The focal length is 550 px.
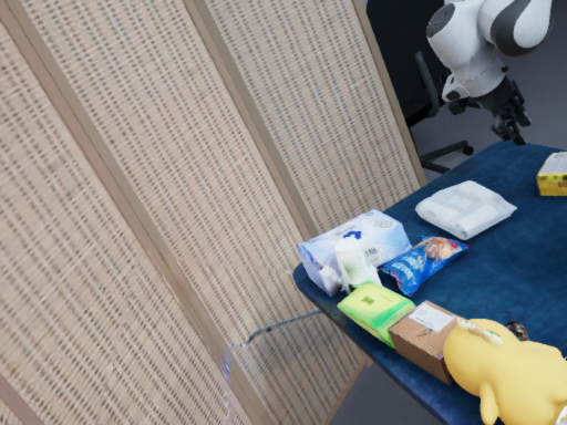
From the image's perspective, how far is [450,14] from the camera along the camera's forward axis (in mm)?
1021

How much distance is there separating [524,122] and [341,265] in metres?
0.53

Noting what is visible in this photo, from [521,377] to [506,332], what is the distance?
3.25 inches

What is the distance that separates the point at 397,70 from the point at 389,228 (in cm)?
159.4

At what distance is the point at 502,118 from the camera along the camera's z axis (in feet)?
3.80

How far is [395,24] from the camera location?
8.167ft

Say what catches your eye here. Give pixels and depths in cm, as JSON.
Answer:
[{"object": "green tissue pack", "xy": [377, 309], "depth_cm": 100.2}, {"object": "blue snack bag", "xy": [440, 255], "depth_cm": 113.2}, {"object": "translucent white package", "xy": [463, 220], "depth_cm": 117.3}]

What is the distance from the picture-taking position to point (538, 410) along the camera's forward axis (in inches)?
27.67

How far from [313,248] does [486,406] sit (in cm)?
53.9

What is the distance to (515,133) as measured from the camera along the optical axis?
3.818 ft

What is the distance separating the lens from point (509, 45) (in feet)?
3.18

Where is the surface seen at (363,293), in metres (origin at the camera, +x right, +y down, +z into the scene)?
(0.154, 0.156, 1.057)

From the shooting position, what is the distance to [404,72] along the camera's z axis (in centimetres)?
261.7

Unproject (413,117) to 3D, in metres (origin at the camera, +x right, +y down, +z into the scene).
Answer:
(0.643, -0.468, 2.730)

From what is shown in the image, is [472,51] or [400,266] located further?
[400,266]

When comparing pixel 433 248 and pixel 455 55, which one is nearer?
pixel 455 55

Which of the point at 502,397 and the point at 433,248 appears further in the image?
the point at 433,248

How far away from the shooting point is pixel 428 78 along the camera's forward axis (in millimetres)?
2638
